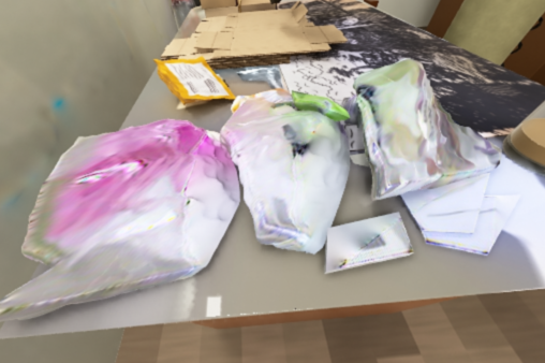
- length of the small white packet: 77 millimeters
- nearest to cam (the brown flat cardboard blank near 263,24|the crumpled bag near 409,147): The crumpled bag
